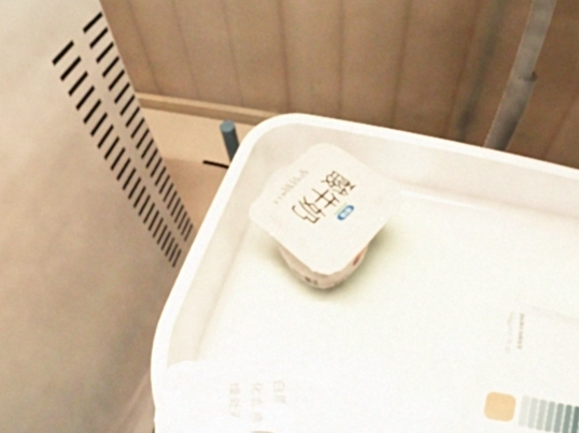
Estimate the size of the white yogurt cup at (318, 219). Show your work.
Real size ≈ 6.9 cm
Edges: (283, 256), (370, 168)
Apparent size = √((370 - 283)² + (256 - 168)²) = 124 px
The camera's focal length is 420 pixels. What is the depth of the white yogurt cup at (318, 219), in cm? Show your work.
Depth = focal length · real size / apparent size = 420 · 6.9 / 124 = 23.4 cm
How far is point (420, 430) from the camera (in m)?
0.20
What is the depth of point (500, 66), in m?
0.44
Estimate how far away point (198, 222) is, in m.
0.54
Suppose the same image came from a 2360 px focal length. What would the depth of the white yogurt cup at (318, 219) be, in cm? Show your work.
Depth = focal length · real size / apparent size = 2360 · 6.9 / 124 = 131.3 cm
